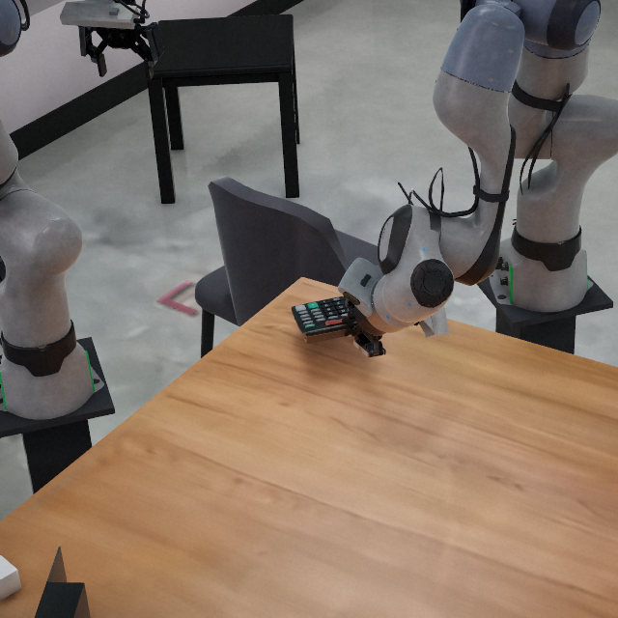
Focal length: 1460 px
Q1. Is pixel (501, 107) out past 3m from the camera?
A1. No.

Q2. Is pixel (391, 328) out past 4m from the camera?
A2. No.

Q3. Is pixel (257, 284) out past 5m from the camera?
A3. No.

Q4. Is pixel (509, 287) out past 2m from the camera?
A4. Yes.

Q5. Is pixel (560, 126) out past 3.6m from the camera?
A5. No.

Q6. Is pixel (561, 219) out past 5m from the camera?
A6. No.

